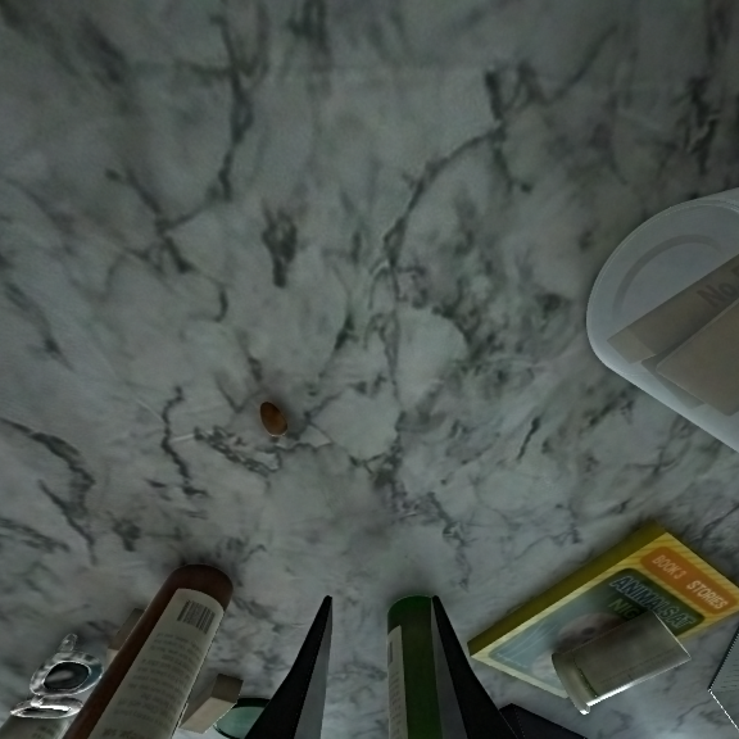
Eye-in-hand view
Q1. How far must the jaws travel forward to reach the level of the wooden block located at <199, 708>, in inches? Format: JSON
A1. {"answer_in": 5.5}

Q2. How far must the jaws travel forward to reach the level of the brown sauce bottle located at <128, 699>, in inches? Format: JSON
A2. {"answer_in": 1.2}

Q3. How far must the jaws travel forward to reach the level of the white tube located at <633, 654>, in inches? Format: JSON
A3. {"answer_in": 3.6}

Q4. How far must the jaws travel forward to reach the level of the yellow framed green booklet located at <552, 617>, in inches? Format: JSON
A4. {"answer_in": 4.3}

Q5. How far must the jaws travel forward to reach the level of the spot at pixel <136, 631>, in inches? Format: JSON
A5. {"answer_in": 2.2}

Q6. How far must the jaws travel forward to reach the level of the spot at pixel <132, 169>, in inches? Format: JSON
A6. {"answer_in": 0.4}

